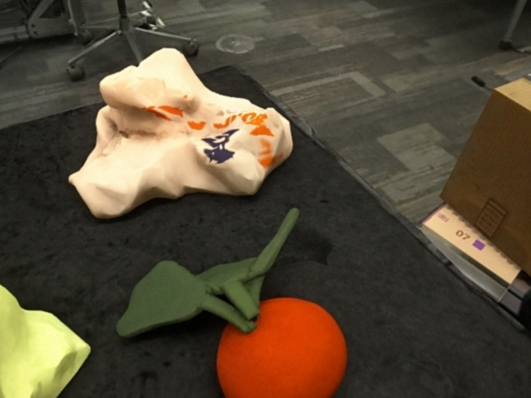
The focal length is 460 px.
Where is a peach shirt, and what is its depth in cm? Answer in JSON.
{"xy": [160, 111], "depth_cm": 41.7}
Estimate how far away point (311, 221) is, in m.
0.424
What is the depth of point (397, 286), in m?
0.375
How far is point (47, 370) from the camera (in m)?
0.293
